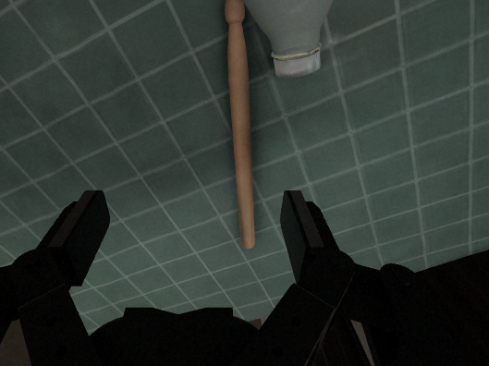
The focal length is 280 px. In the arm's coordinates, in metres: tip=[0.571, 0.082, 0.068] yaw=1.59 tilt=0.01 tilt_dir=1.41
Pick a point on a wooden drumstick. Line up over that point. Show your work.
Wooden drumstick: at (239, 98)
Where the gripper would land: (202, 113)
Offset right in the picture ≈ 0.029 m
Offset up in the picture ≈ 0.019 m
Picture right, in the arm's axes = (cos(yaw), sin(yaw)) = (cos(1.59), sin(1.59)) = (-0.019, 1.000)
Picture up, in the arm's axes = (-sin(yaw), cos(yaw)) = (-1.000, -0.019)
Move = offset right × picture right + offset up × picture up = 0.029 × (-0.019, 1.000) + 0.019 × (-1.000, -0.019) = (-0.020, 0.029) m
Target = tip + move = (0.571, 0.082) + (-0.020, 0.029) = (0.551, 0.111) m
Distance to move = √((-0.020)² + 0.029²) = 0.035 m
Lined up before moving (within 0.02 m)? 0.035 ≥ 0.02, so no
